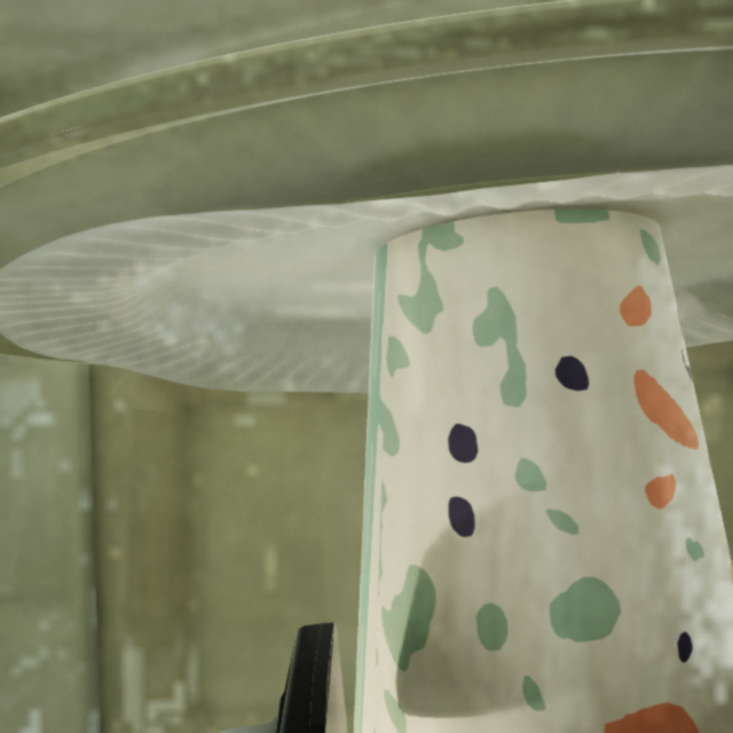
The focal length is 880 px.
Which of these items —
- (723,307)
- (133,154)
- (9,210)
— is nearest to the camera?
(133,154)

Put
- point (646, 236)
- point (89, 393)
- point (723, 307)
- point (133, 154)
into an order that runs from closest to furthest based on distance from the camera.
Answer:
1. point (133, 154)
2. point (646, 236)
3. point (723, 307)
4. point (89, 393)

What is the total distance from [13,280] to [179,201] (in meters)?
0.031

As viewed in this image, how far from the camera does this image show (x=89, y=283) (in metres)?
0.156

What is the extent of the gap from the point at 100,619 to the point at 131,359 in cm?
15.9

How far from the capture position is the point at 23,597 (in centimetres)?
31.6

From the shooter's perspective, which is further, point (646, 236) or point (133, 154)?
point (646, 236)

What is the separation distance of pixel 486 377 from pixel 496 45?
0.078m

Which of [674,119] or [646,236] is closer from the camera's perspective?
[674,119]

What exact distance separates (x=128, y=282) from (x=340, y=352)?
12.9cm

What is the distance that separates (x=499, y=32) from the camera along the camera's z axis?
0.081 meters

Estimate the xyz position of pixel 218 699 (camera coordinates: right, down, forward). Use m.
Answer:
(-0.063, 0.142, 0.378)

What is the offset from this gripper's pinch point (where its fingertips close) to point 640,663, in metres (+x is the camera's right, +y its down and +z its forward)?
(0.005, 0.000, -0.023)

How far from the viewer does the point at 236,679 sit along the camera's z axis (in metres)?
0.379

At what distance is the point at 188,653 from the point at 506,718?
26.6 centimetres

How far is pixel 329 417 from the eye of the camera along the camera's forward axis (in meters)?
0.387

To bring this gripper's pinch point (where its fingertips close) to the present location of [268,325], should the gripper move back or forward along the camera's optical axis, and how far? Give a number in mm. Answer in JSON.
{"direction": "forward", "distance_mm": 94}

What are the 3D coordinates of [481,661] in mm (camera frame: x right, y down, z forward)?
(19, 48, 144)

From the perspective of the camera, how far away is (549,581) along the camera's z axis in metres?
0.143

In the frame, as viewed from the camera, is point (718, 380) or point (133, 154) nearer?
point (133, 154)

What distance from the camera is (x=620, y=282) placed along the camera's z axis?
156mm

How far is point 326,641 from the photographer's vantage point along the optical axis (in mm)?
139

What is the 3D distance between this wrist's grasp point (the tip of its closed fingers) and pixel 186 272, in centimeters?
10.6

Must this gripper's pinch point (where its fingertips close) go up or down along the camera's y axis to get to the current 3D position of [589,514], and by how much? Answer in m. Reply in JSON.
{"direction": "up", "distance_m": 0.023}

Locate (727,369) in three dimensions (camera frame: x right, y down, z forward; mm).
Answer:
(155, 1, 379)

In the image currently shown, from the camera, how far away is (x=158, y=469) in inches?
14.88

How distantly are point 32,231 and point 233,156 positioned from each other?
5.2 centimetres
